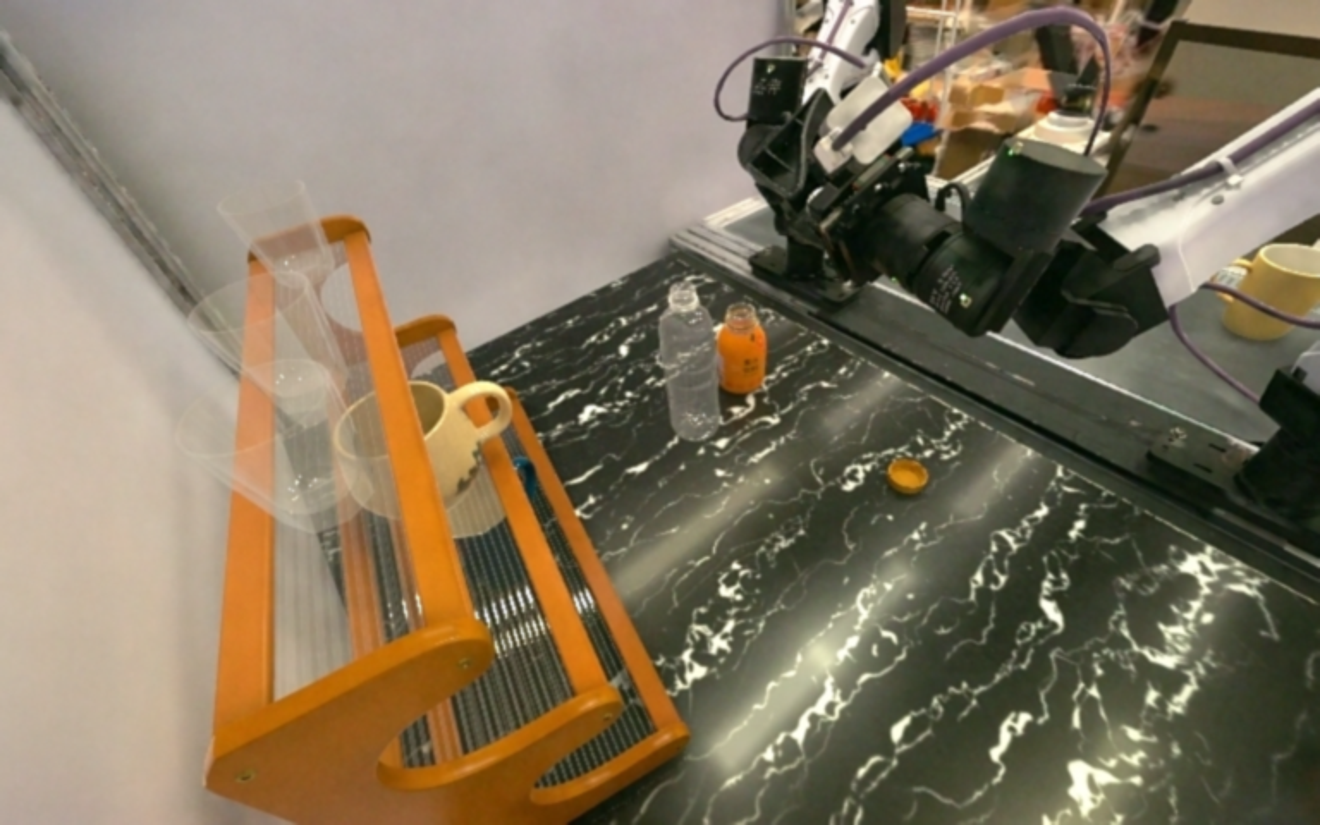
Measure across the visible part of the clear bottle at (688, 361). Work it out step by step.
Real size ~ 6.2 cm
Opposite edges: (661, 364), (716, 359)
Size in the image = sqrt((716 - 661)**2 + (364 - 359)**2) = 55 px
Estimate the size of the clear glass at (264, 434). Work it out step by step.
Real size ~ 8.7 cm
Opposite edges: (236, 374), (311, 532)
Size in the image = sqrt((311 - 236)**2 + (532 - 374)**2) = 175 px
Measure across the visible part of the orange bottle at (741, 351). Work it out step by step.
Real size ~ 12.2 cm
Opposite edges: (741, 302), (741, 393)
Size in the image = 393 - 302 = 91 px
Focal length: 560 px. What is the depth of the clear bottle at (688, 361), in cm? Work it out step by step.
Depth = focal length * real size / size in the image = 560 * 6.2 / 55 = 63.1 cm
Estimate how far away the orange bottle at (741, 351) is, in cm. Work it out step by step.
Depth = focal length * real size / size in the image = 560 * 12.2 / 91 = 75.1 cm
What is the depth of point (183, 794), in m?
0.216
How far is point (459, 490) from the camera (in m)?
0.441
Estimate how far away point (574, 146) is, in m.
0.894
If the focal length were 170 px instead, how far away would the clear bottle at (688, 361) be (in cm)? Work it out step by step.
Depth = focal length * real size / size in the image = 170 * 6.2 / 55 = 19.2 cm
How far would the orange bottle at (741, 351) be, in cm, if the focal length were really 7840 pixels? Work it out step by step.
Depth = focal length * real size / size in the image = 7840 * 12.2 / 91 = 1051.1 cm
